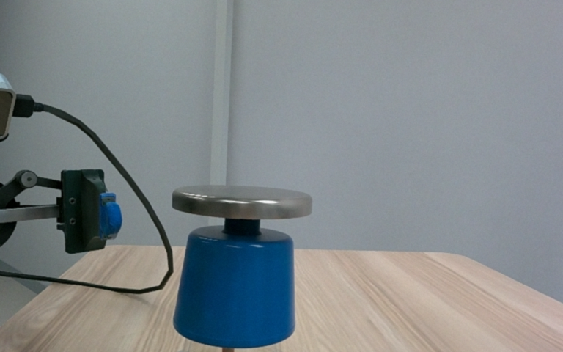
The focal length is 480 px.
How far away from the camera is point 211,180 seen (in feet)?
5.150

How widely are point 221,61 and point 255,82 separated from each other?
0.488ft

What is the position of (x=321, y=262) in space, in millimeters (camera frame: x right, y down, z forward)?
(59, 128, 713)

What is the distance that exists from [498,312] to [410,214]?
603mm

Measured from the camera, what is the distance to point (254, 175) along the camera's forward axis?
4.842 ft

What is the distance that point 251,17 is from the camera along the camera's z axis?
1.471m

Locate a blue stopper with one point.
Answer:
(238, 265)

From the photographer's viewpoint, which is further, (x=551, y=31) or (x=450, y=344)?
(x=551, y=31)

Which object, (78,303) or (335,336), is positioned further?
(78,303)

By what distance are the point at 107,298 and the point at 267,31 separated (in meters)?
1.083

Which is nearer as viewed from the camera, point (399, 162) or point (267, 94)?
point (399, 162)

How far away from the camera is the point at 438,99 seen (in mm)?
1076

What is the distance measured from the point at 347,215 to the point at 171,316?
82.7 centimetres

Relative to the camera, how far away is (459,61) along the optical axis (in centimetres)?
104.2

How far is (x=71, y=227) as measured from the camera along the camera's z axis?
1.150ft

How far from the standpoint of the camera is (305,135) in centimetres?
133.6

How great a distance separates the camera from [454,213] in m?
1.055

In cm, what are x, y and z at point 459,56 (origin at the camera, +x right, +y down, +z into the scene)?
(38.6, -26.0, 104.2)
